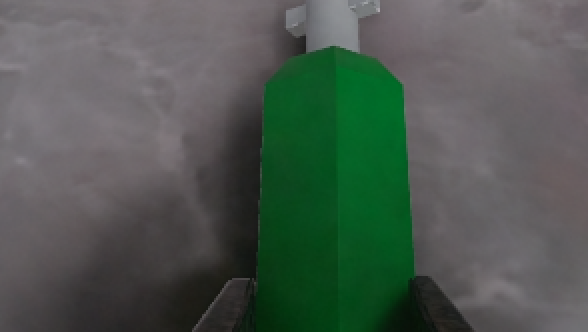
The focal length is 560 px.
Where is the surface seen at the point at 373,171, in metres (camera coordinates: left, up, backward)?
(-0.015, -0.001, -0.101)

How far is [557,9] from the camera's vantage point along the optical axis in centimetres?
14.5

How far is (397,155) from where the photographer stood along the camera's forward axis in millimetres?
105

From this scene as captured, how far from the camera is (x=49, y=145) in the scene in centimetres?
13.5

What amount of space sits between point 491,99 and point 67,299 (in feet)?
0.354

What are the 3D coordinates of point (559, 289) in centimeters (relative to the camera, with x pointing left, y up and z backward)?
(-5.8, -2.7, -12.3)

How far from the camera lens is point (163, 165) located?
0.133 meters

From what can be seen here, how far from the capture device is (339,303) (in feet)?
0.297

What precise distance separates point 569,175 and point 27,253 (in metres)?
0.125

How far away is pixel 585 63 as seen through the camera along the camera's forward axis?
0.459 feet

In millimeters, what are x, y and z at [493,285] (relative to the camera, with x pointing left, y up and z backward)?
(-44, -26, -123)

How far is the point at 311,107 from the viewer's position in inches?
4.10

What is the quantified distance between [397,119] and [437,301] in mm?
35

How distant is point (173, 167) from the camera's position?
13.3cm

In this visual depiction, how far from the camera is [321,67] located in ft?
0.349
